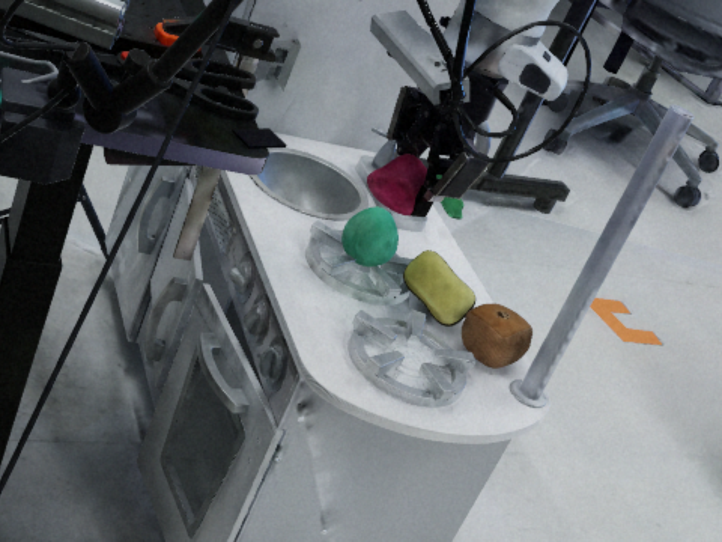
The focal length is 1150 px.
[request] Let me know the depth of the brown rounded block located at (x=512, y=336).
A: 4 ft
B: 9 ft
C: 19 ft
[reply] A
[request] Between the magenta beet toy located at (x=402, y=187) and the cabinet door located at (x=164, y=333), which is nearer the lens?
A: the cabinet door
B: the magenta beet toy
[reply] B
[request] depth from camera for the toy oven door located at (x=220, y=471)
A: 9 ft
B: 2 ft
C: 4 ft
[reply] C
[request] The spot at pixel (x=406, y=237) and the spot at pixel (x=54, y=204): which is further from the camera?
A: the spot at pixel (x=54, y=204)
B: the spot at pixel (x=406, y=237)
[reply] B
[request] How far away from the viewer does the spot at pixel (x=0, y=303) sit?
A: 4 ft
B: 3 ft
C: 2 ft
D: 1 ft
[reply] A
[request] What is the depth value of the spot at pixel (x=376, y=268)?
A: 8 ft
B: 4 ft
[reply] B
